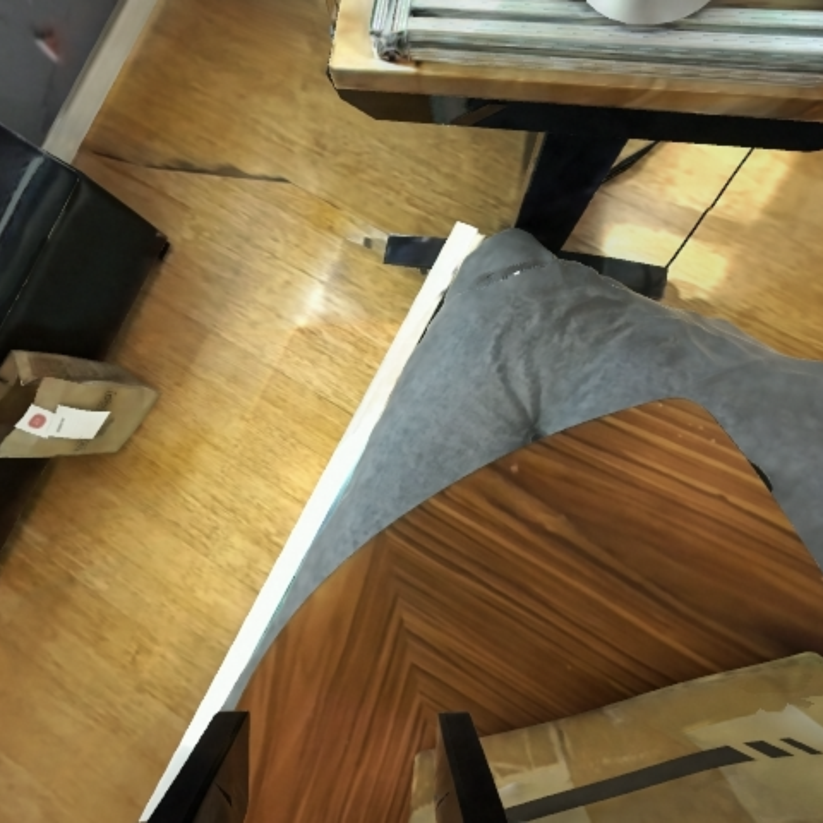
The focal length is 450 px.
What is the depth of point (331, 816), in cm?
24.1
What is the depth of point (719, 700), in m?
0.19
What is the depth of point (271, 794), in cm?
24.7
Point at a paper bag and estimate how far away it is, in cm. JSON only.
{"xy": [26, 407], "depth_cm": 112.8}
